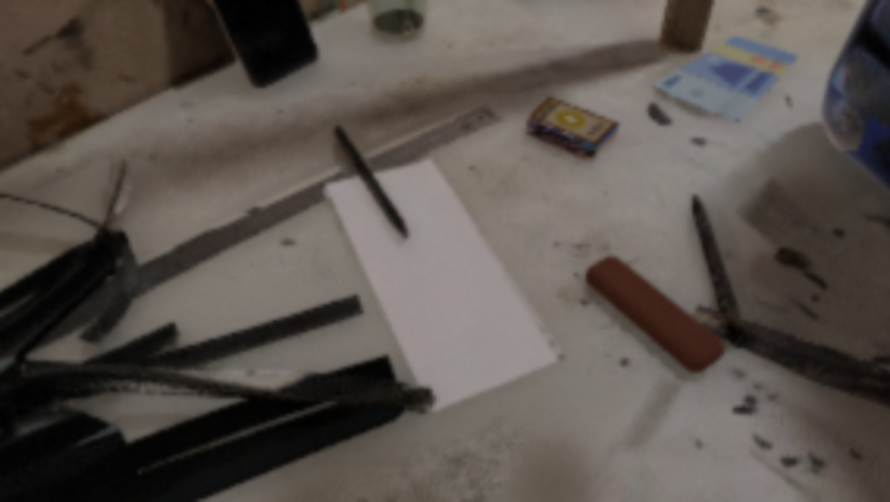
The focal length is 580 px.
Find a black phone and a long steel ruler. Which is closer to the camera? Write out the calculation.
Black phone: pixel (252, 17), depth ≈ 49.2 cm
Long steel ruler: pixel (202, 252), depth ≈ 36.7 cm
Depths: 36.7 < 49.2
Closer to the camera: long steel ruler
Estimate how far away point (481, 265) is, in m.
0.351
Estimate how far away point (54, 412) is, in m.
0.284
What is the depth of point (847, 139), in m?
0.394
